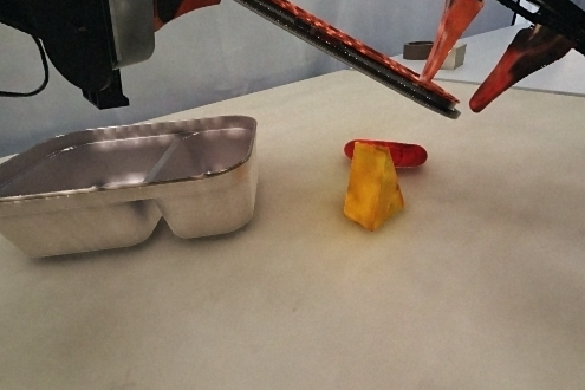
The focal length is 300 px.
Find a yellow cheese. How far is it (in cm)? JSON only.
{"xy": [374, 181], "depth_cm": 24.5}
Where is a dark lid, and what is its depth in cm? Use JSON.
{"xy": [303, 27], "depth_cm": 20.5}
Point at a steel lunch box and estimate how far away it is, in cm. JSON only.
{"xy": [123, 193], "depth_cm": 21.8}
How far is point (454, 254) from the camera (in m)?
0.228
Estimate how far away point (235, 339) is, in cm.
18.0
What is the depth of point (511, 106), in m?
0.508
